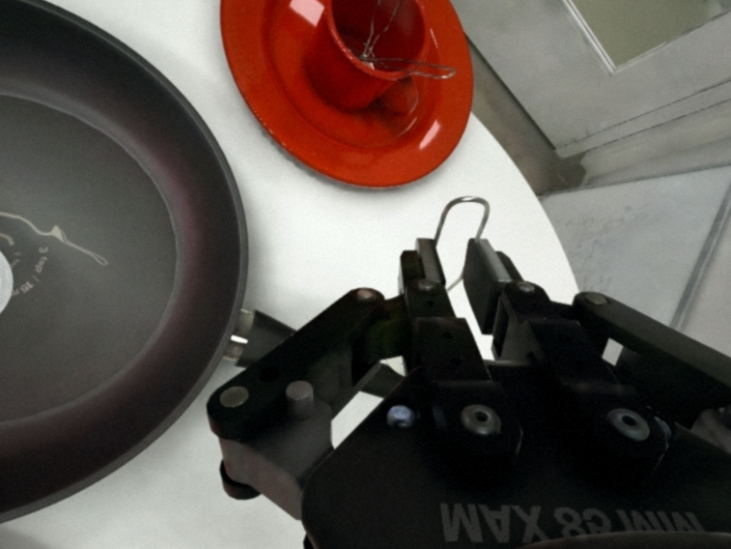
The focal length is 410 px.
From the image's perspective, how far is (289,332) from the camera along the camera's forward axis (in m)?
0.302

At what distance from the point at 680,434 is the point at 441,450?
0.047 metres

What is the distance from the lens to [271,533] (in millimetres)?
348

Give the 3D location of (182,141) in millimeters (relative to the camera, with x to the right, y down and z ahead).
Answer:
(-135, -98, 303)

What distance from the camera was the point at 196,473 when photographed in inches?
12.83

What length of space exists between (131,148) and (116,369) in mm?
166

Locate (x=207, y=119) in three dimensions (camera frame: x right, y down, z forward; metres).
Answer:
(-0.133, -0.130, 0.345)

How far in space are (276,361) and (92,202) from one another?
28.4cm

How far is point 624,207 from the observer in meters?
1.220

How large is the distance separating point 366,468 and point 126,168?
0.322m

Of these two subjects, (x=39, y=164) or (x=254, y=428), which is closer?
(x=254, y=428)

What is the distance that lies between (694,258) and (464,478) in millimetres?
1154

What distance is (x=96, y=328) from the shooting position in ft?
0.976

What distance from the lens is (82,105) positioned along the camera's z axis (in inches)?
11.76

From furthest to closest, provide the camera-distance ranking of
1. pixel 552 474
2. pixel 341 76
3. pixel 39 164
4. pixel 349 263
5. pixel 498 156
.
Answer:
pixel 498 156
pixel 349 263
pixel 341 76
pixel 39 164
pixel 552 474

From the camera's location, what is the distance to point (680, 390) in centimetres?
9.8

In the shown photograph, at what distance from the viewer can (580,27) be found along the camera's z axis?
121.0cm

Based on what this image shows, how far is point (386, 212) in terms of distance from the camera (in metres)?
0.415

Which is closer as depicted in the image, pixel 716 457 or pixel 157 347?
pixel 716 457

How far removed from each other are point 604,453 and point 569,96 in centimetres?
160.1

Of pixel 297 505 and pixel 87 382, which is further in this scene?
pixel 87 382

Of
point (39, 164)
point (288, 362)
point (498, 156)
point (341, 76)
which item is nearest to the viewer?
point (288, 362)

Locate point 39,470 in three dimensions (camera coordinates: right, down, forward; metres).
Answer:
(-0.204, 0.122, 0.257)
